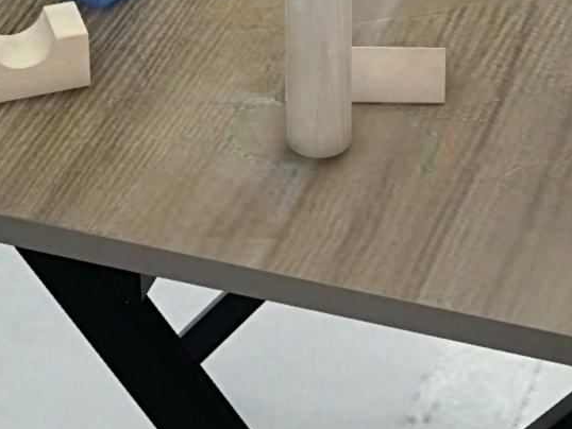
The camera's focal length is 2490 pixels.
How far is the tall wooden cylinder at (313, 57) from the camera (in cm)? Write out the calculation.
Actual size ~ 2.9 cm
Endpoints: (286, 57), (351, 57)
Size in pixels = 351 - 286 = 65 px
Distance from the camera = focal length * actual size / size in pixels = 2490 * 2.9 / 65 = 111.1 cm
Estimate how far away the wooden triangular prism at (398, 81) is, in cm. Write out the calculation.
Actual size ~ 2.6 cm
Endpoints: (398, 47), (398, 102)
Size in pixels = 102 - 47 = 55 px
Distance from the camera = focal length * actual size / size in pixels = 2490 * 2.6 / 55 = 117.7 cm
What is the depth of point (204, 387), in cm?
113.4
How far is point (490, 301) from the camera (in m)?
1.048
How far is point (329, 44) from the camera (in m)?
1.087
